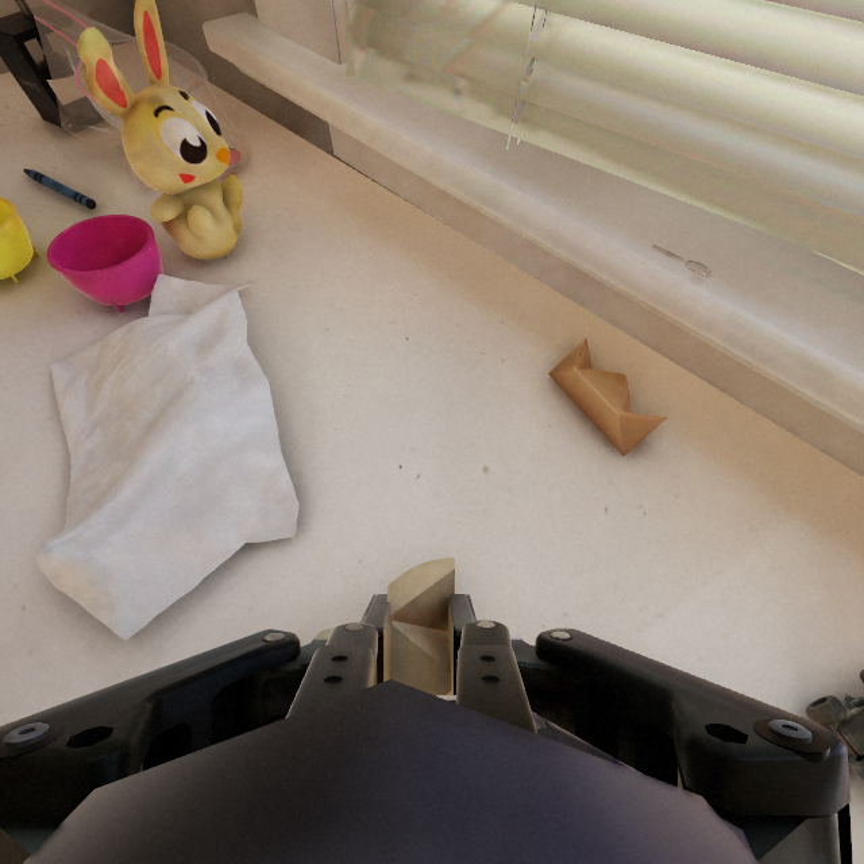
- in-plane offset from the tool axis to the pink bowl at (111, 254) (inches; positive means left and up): (+8.2, +7.7)
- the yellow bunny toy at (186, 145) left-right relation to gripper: left
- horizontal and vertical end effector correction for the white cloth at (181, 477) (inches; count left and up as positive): (+4.1, +2.0)
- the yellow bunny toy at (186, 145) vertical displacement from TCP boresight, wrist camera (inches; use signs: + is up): +9.2
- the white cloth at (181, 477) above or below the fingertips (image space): above
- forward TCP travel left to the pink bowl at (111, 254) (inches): 5.2
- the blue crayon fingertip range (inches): 16.3
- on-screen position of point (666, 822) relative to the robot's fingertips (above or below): below
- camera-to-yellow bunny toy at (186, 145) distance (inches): 10.3
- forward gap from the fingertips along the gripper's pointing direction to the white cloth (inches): 1.4
